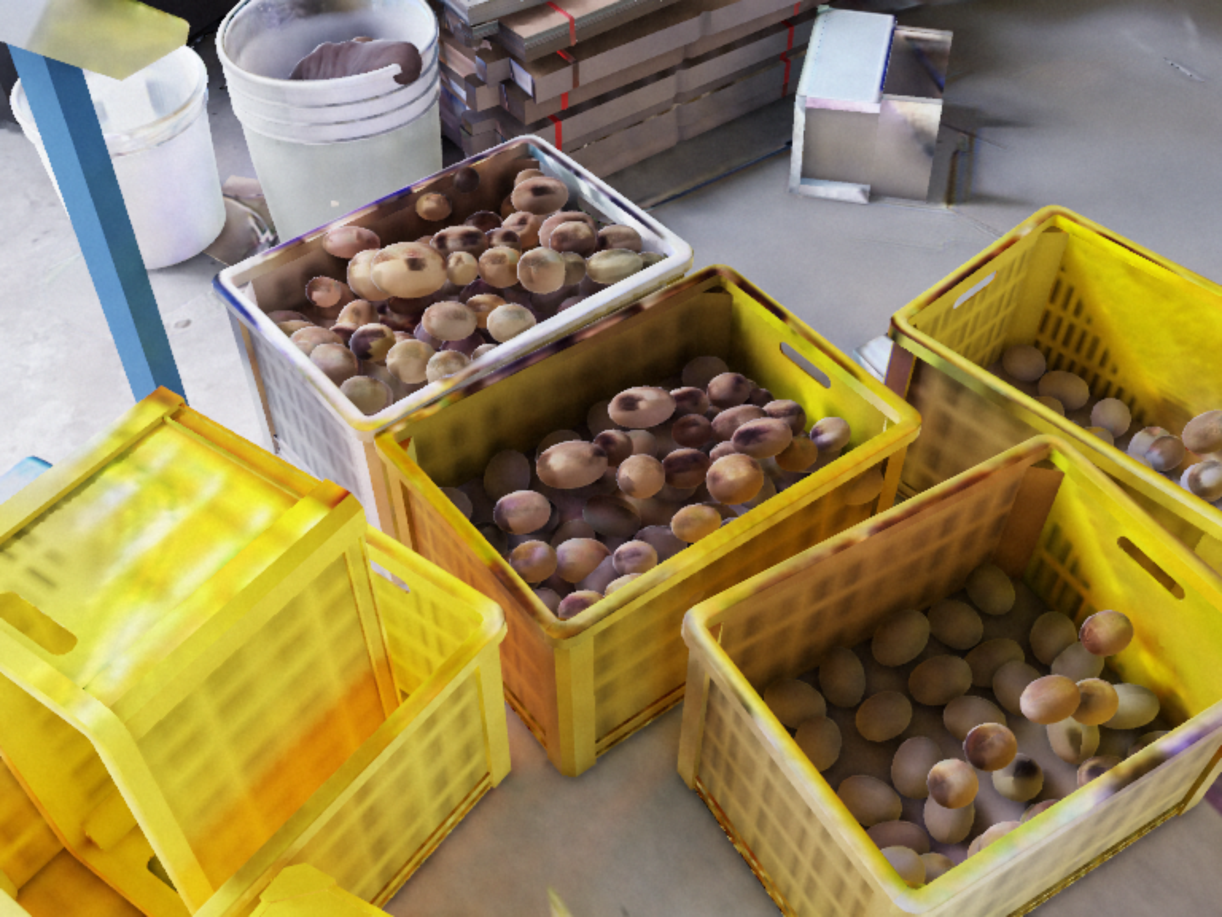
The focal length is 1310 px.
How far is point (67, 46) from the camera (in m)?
1.11
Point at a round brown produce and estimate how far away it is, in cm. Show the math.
Pixel: (748, 476)
Endpoints: (706, 479), (763, 479)
Span in the image = 763 - 706 = 57 px
Physical span ~ 6.0 cm
Depth = focal length * physical span / span in the image = 1310 * 6.0 / 57 = 137.9 cm
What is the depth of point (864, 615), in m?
1.43
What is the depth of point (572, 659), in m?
1.26
